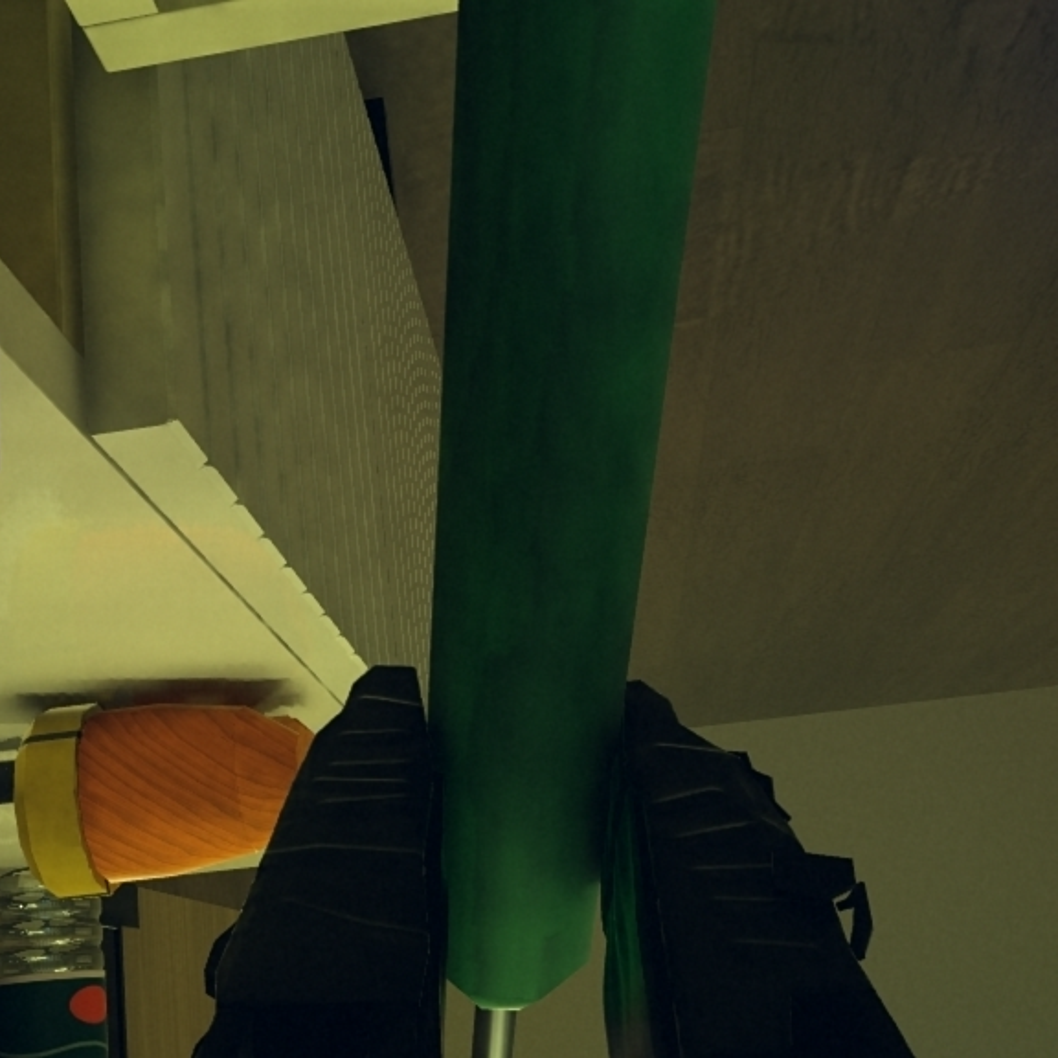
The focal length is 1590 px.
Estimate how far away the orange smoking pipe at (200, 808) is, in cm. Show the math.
Actual size ≈ 4.8 cm
Opposite edges: (188, 703), (207, 866)
Size in pixels = √((207 − 188)² + (866 − 703)²) = 164 px
Distance from the camera = focal length × actual size / size in pixels = 1590 × 4.8 / 164 = 46.5 cm
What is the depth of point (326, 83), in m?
0.58
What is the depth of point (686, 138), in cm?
7.7
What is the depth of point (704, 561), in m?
2.04
